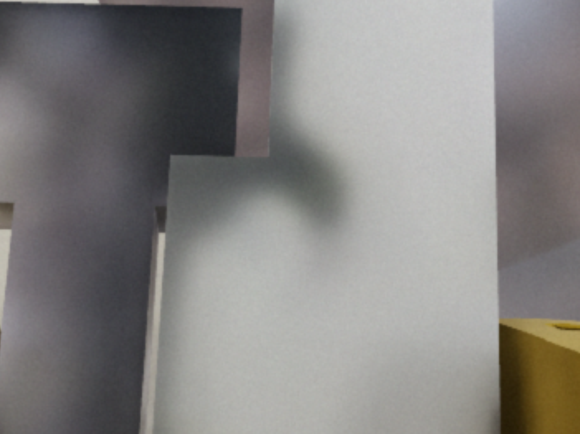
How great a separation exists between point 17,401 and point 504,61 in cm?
12.0

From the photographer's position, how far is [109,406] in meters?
0.077

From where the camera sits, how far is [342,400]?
7.4 centimetres

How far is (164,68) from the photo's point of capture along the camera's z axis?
87 mm

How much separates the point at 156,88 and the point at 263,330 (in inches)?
0.98

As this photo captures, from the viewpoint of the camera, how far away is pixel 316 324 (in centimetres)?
7.6

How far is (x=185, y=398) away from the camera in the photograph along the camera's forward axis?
0.240 ft

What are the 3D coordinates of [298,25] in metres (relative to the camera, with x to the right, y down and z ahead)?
(0.001, -0.016, 0.083)

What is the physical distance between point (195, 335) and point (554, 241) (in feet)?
0.333

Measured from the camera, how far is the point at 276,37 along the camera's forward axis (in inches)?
3.26

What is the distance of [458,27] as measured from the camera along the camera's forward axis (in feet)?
0.277

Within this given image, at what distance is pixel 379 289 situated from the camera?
3.03 inches

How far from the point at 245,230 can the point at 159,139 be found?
0.013m

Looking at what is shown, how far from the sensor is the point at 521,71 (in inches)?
6.78

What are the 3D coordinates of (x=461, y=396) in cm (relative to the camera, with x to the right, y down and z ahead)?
(1.3, 1.4, 7.5)

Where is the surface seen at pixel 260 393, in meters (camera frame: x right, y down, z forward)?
(-0.002, 0.013, 0.074)
